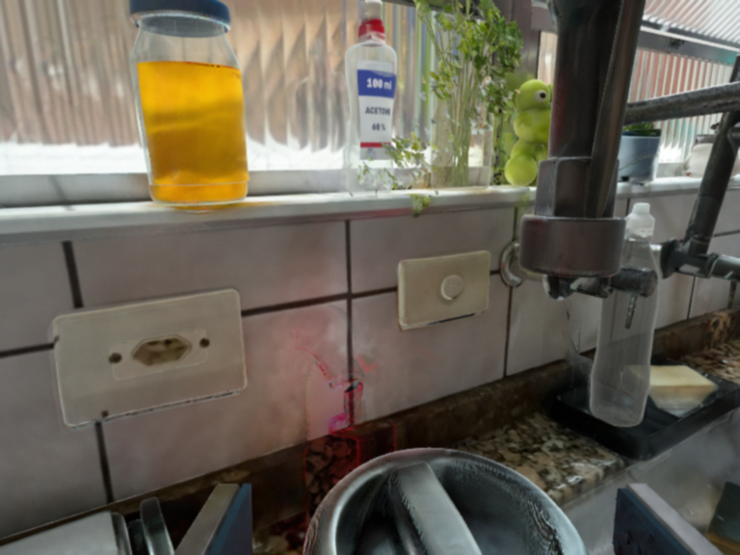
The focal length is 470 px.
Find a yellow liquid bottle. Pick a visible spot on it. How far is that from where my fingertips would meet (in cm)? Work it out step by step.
Where the fingertips would meet: at (431, 519), depth ≈ 12.2 cm
Yellow liquid bottle: at (170, 74), depth ≈ 29.8 cm
Ahead = object depth - fingertip depth = 29.8 - 12.2 = 17.6 cm
Right of the fingertips ≈ -14.4 cm
Down from the fingertips ≈ -19.3 cm
Distance = sqrt(ahead^2 + right^2 + down^2) = sqrt(17.6^2 + (-14.4)^2 + (-19.3)^2) = 29.8 cm
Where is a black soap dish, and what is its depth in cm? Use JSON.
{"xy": [660, 434], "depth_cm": 48.0}
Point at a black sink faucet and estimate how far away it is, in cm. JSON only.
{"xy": [583, 229], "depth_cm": 21.5}
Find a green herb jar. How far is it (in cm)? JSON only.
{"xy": [465, 140], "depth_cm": 44.4}
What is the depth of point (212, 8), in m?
0.305
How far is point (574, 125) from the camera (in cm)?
21.8
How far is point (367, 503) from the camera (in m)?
0.113
